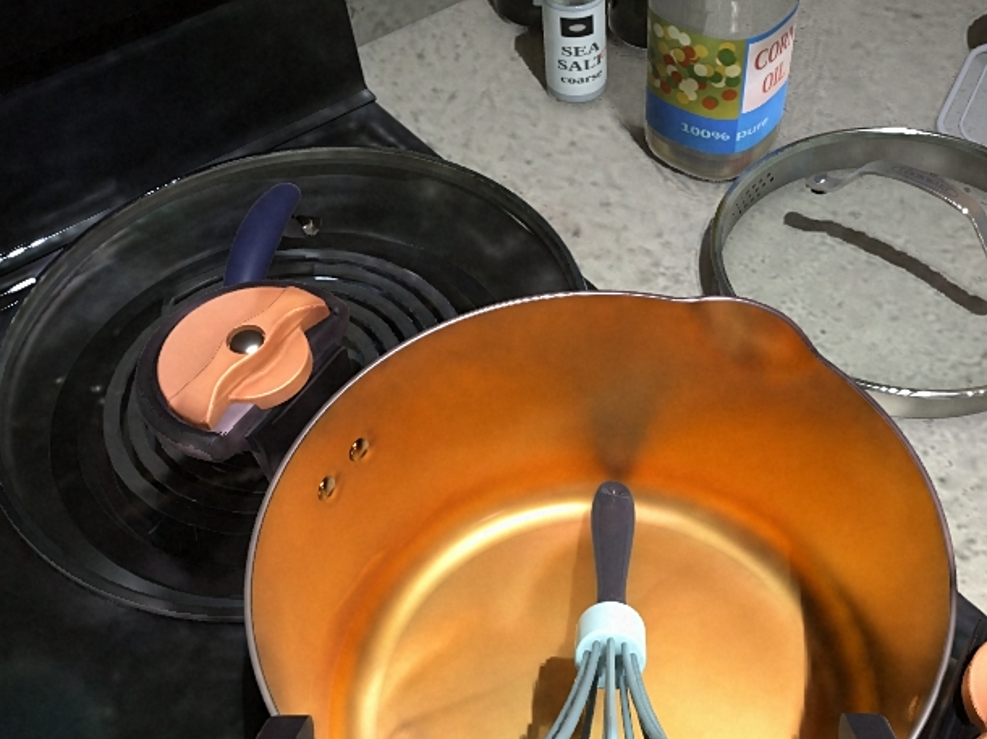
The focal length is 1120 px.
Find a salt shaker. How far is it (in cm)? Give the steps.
Location: (584, 41)
Endpoints: (545, 50), (606, 48)
Apparent size = sqrt((606 - 545)**2 + (50 - 48)**2) = 61 px
Physical size ~ 4.2 cm
Depth = focal length * physical size / apparent size = 1120 * 4.2 / 61 = 77.1 cm
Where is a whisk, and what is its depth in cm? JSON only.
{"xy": [620, 634], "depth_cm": 37.6}
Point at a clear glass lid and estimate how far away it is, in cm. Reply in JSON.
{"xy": [968, 277], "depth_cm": 61.7}
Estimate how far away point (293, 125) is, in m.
0.70
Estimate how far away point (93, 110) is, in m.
0.61
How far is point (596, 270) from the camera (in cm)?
69.3
